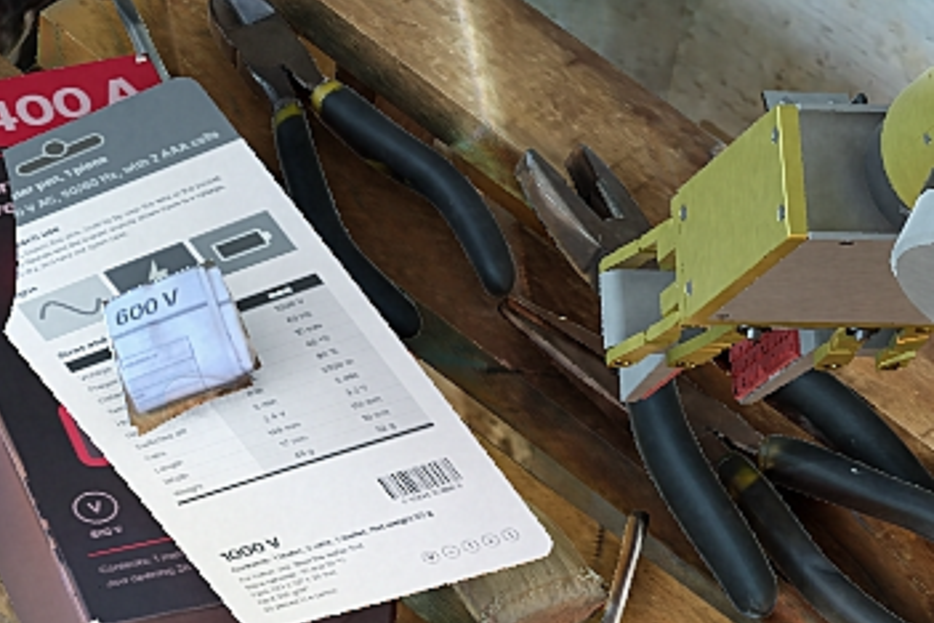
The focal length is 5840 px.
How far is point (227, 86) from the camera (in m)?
2.007
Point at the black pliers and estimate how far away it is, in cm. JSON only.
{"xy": [669, 440], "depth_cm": 186.6}
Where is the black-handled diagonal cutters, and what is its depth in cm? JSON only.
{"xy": [267, 65], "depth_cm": 199.6}
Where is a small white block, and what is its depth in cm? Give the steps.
Location: (198, 318)
Edges: (147, 282), (200, 404)
Span in pixels = sqrt((200 - 147)^2 + (404 - 282)^2) = 133 px
True span: about 4.1 cm
Depth = focal length * true span / span in pixels = 5840 * 4.1 / 133 = 180.0 cm
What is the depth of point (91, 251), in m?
1.857
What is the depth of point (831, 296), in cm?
170.7
